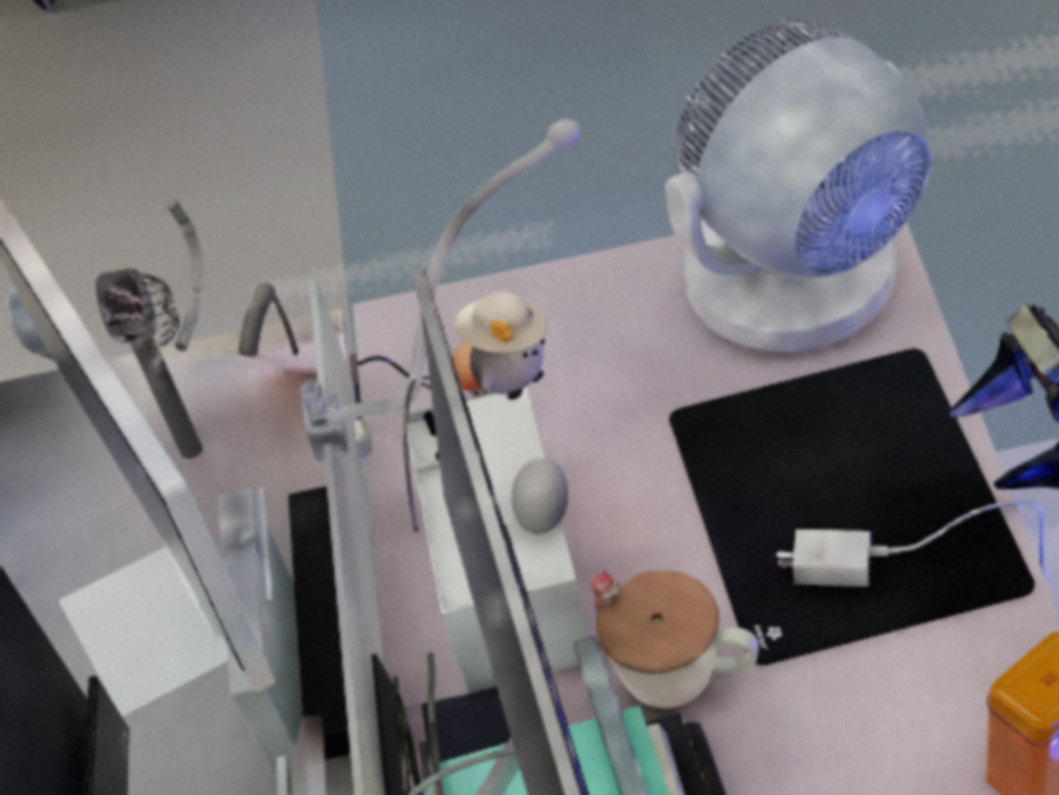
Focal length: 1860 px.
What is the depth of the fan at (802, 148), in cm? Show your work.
True span ≈ 32.0 cm
Endpoints: (739, 343), (842, 30)
Span in the image = √((842 − 739)² + (343 − 30)²) = 330 px
Depth = focal length × true span ÷ span in the image = 1860 × 32.0 ÷ 330 = 180.4 cm
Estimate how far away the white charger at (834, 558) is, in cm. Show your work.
True span ≈ 6.6 cm
Endpoints: (793, 558), (869, 558)
Span in the image = 869 − 793 = 76 px
Depth = focal length × true span ÷ span in the image = 1860 × 6.6 ÷ 76 = 161.5 cm
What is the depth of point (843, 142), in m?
1.631
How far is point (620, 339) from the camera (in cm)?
188.6
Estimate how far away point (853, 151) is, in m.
1.641
